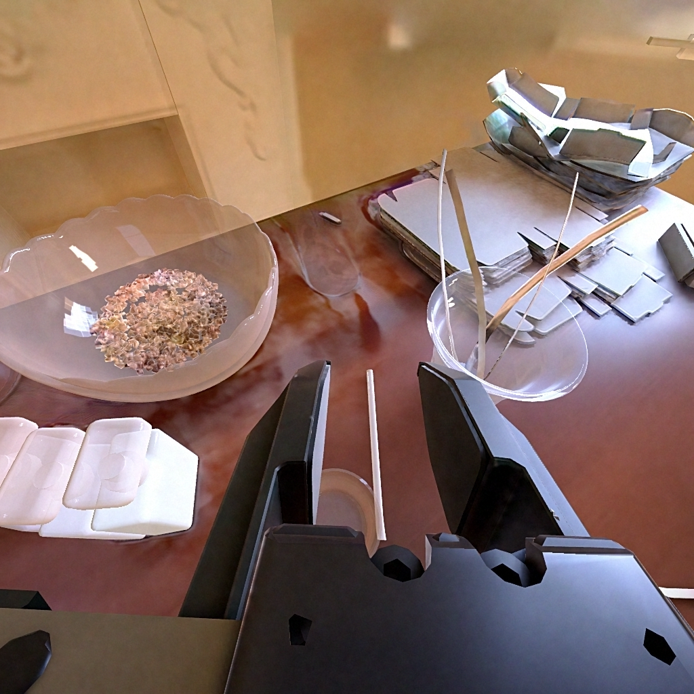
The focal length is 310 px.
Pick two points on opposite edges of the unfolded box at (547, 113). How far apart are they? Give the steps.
True size ≈ 22.0 cm
Endpoints: (490, 97), (651, 144)
Size in pixels = √((651 - 490)² + (144 - 97)²) = 168 px
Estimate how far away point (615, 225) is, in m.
0.190
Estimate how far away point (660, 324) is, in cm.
32.2
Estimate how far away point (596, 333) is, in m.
0.312
